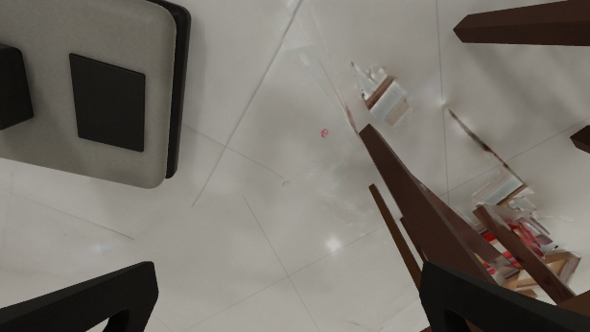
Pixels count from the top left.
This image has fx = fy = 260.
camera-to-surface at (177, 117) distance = 73 cm
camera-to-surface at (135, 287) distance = 8 cm
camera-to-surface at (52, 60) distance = 56 cm
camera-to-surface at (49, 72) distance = 57 cm
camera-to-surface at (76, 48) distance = 55 cm
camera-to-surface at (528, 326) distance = 5 cm
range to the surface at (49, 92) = 59 cm
